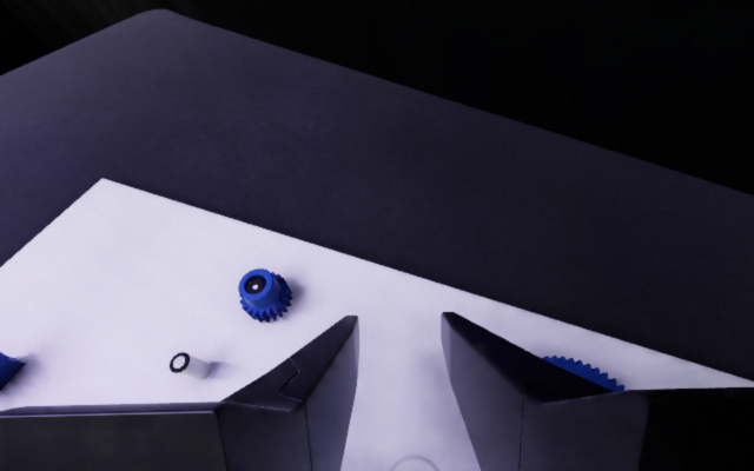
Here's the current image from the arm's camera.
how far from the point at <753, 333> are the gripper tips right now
172 mm
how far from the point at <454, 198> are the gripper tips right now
114 mm
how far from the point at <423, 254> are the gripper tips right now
75 mm
